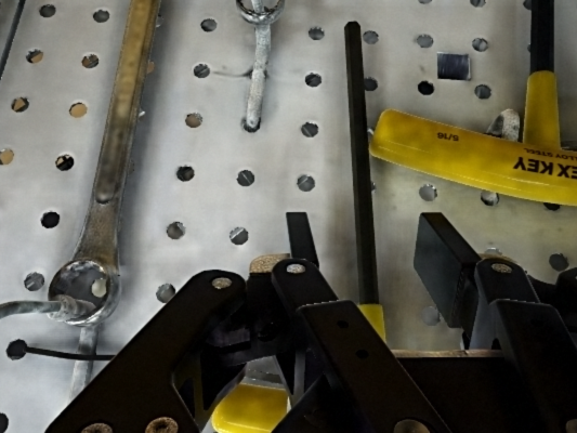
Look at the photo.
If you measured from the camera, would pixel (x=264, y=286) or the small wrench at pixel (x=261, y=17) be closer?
Pixel (x=264, y=286) is closer to the camera.
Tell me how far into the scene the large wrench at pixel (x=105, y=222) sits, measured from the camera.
Maybe 0.182 metres.
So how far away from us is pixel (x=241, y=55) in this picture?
0.224 metres or so.
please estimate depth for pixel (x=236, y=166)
Maybe 0.206 metres.
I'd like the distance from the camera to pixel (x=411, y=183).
It's 0.206 metres away.
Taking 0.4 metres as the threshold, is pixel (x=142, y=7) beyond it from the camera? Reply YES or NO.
NO
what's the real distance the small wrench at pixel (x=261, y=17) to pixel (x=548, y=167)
About 0.124 metres apart.
